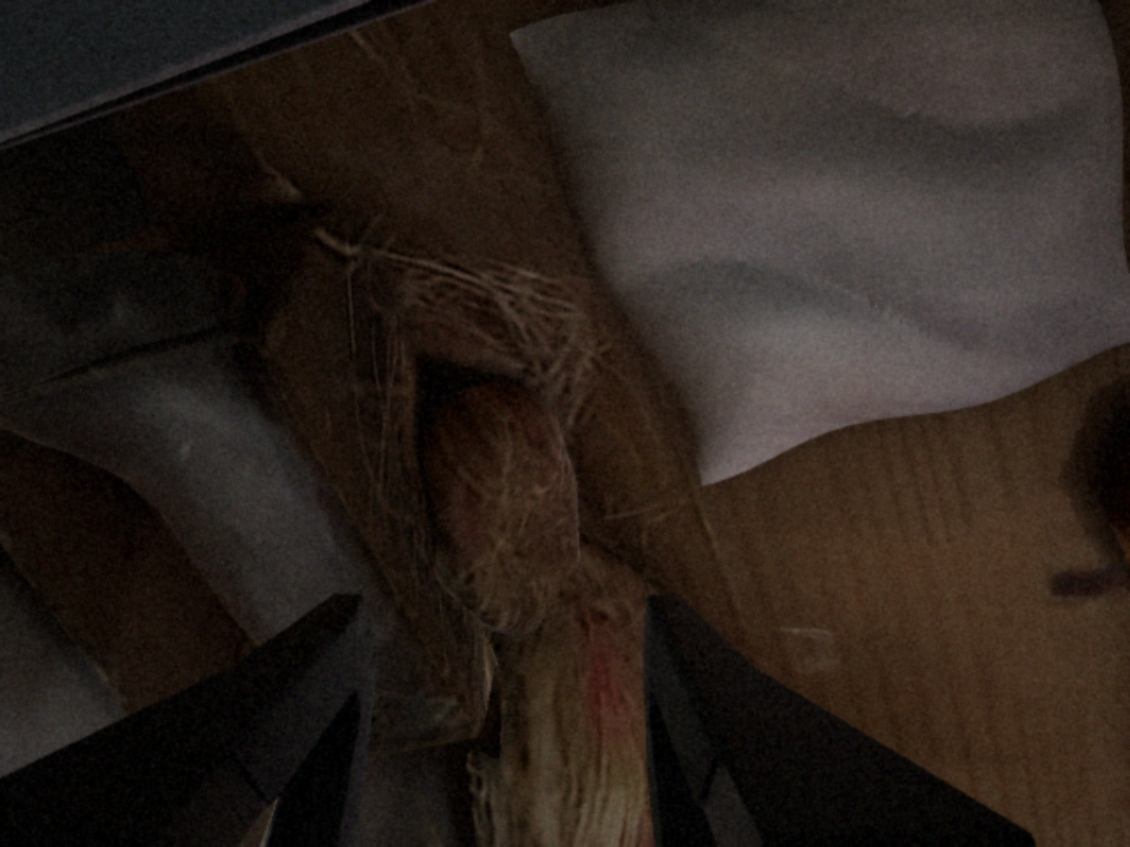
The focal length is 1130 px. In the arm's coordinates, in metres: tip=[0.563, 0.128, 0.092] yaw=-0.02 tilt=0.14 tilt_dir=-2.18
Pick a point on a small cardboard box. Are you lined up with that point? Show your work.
Small cardboard box: at (322, 374)
Spot straight below the gripper: (583, 198)
Offset right in the image ≈ -0.059 m
Offset up in the image ≈ -0.026 m
Image right, in the arm's axes = (cos(yaw), sin(yaw)) = (cos(-0.02), sin(-0.02)) = (1.000, -0.020)
Image up, in the arm's axes = (-sin(yaw), cos(yaw)) = (0.020, 1.000)
Move = offset right × image right + offset up × image up = -0.059 × (1.000, -0.020) + (-0.026) × (0.020, 1.000) = (-0.060, -0.025) m
Goal = tip + move = (0.563, 0.128) + (-0.060, -0.025) = (0.503, 0.103) m
Length of the move = √((-0.060)² + (-0.025)²) = 0.065 m
Lined up (within 0.02 m)? 0.065 ≥ 0.02, so no
